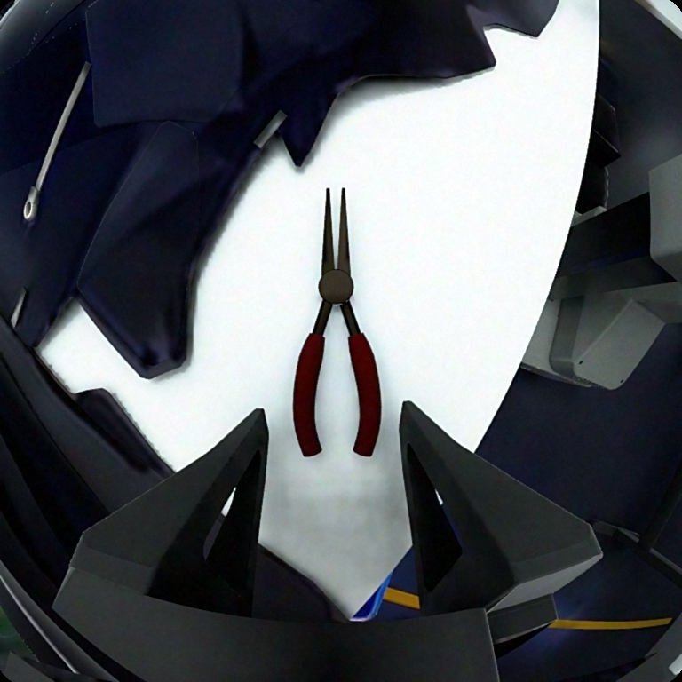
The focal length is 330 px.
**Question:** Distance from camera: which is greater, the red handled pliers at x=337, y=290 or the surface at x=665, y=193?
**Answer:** surface at x=665, y=193

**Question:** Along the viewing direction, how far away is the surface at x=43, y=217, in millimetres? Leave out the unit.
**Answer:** 124

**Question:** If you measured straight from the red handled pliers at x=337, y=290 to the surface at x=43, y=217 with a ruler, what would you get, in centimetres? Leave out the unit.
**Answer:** 17.9

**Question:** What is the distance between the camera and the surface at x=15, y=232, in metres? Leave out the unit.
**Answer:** 0.128

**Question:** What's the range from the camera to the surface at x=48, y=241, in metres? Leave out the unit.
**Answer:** 0.126

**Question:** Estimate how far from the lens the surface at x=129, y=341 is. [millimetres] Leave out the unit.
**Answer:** 129

